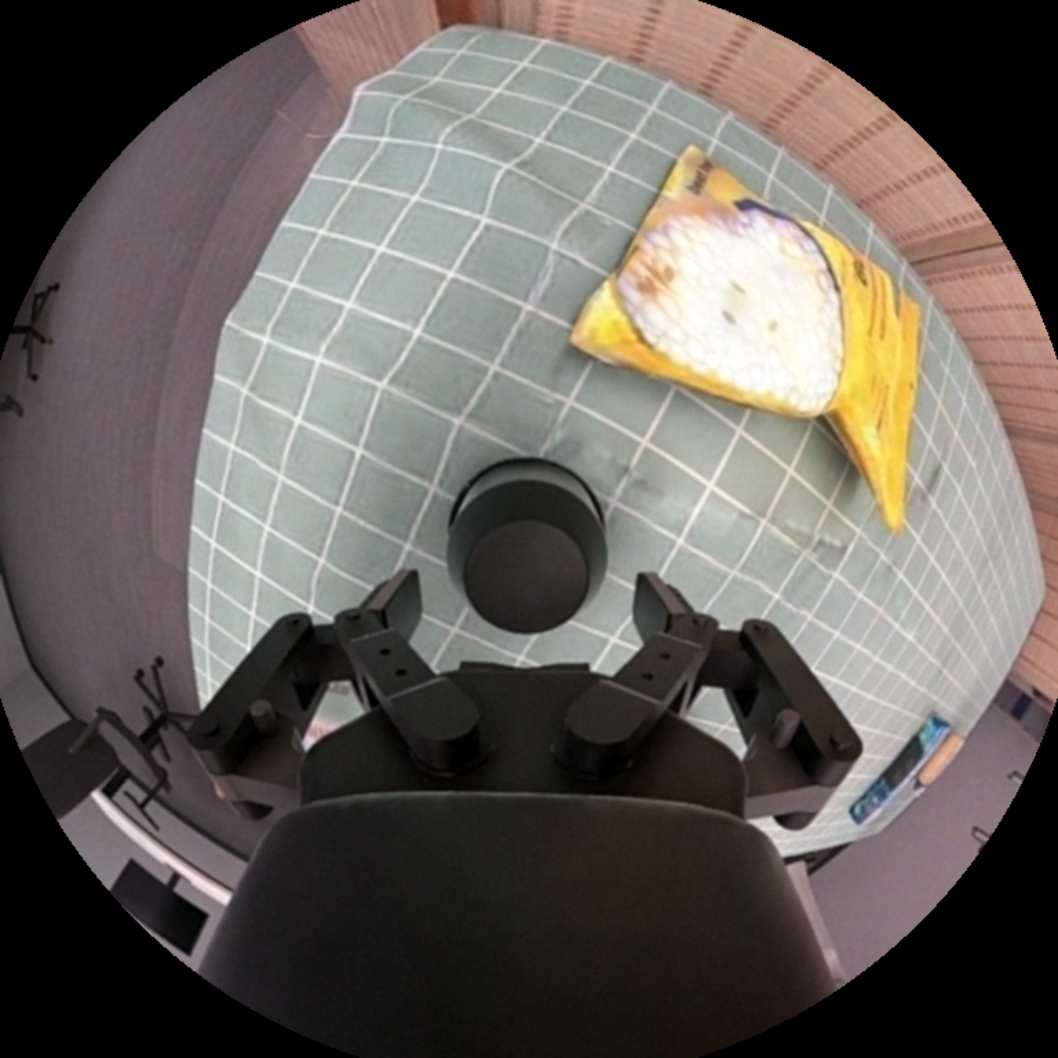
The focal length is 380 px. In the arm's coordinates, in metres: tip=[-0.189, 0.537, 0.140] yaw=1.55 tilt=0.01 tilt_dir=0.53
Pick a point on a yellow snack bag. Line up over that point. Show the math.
Yellow snack bag: at (836, 336)
Where the gripper would land: (528, 539)
Gap right in the picture ~ 0.155 m
Gap up in the picture ~ 0.124 m
Picture right, in the arm's axes = (cos(yaw), sin(yaw)) = (cos(1.55), sin(1.55)) = (0.021, 1.000)
Picture up, in the arm's axes = (-sin(yaw), cos(yaw)) = (-1.000, 0.021)
Move = gap right * picture right + gap up * picture up = 0.155 * (0.021, 1.000) + 0.124 * (-1.000, 0.021) = (-0.121, 0.158) m
Goal = tip + move = (-0.189, 0.537) + (-0.121, 0.158) = (-0.310, 0.695) m
Distance to move = sqrt((-0.121)**2 + 0.158**2) = 0.199 m
Lined up before the move (within 0.02 m)? 0.199 >= 0.02, so no
